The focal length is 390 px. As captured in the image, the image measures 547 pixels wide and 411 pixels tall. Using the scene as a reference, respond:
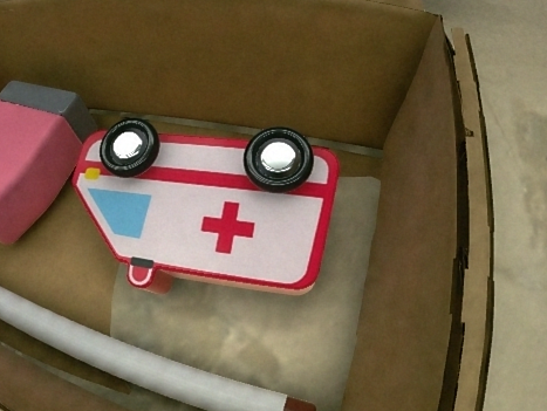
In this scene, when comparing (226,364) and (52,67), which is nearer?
(226,364)

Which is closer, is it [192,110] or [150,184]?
[150,184]

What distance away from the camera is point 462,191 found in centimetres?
6.6

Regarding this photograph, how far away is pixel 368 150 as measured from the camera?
0.123 metres

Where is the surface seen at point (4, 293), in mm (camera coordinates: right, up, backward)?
(-78, -26, -91)

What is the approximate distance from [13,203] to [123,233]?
0.043 meters

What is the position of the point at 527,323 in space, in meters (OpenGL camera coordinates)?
(0.075, -0.034, -0.093)

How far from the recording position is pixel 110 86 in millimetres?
123

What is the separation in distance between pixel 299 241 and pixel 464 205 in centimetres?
3.8

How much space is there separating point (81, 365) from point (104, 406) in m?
0.023

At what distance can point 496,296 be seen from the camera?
98mm

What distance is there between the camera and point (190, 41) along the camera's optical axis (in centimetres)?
10.2

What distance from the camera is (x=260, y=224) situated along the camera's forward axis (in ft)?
0.291

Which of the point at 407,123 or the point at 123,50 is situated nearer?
the point at 407,123

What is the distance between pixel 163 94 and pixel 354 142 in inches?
2.54

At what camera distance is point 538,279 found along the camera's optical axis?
3.92 inches

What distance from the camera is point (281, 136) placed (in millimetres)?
91
